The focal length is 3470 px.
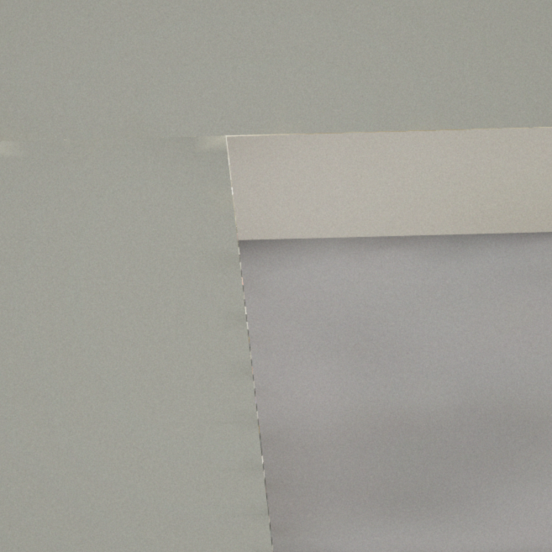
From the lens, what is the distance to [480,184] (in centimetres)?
380.8

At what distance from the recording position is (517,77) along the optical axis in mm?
3608

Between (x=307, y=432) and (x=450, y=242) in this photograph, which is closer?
(x=450, y=242)

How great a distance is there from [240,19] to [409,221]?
18.28 inches

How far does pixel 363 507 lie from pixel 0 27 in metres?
1.28

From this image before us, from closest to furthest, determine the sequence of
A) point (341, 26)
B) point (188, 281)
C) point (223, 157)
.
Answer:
point (341, 26) → point (223, 157) → point (188, 281)

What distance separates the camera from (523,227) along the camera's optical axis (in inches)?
153.39

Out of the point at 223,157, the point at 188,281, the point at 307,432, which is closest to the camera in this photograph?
the point at 223,157

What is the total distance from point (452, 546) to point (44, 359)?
79.3 centimetres

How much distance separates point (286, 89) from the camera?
3.63 metres

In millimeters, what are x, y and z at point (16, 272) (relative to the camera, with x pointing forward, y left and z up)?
(3985, 298, 4)

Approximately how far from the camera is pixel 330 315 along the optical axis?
4.10 meters

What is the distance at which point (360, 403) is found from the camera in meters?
4.32

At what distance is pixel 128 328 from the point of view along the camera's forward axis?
161.91 inches

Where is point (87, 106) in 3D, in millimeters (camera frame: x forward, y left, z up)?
(3655, 198, 179)

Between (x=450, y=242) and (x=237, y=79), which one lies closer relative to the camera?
(x=237, y=79)

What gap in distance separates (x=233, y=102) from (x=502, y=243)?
0.45 metres

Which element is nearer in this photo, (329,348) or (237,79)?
(237,79)

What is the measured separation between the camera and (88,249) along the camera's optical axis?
393.6 cm

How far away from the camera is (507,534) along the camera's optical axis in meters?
4.68

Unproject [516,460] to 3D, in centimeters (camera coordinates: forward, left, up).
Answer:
(447.3, -30.9, -23.8)

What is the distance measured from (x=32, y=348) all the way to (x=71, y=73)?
2.097ft

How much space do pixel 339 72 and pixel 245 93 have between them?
105 mm
